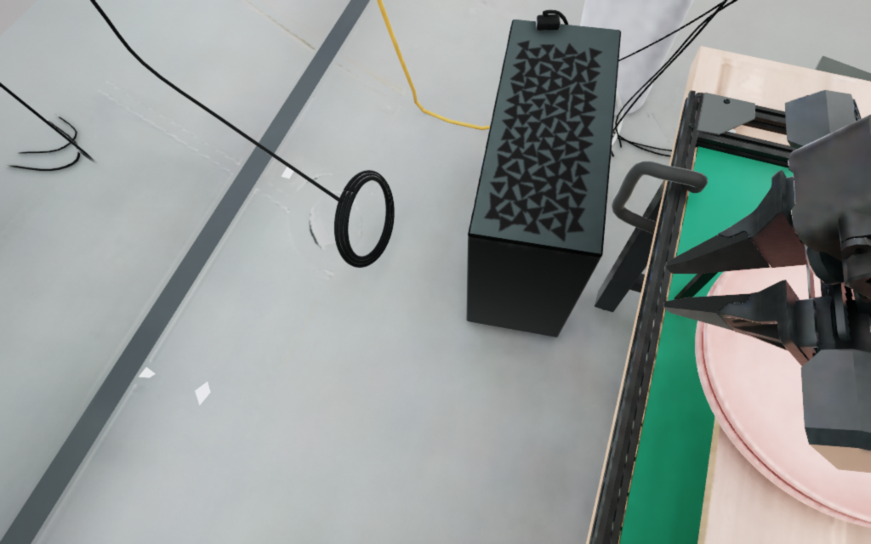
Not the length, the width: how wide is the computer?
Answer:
9.3 inches.
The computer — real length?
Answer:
27.6 inches.
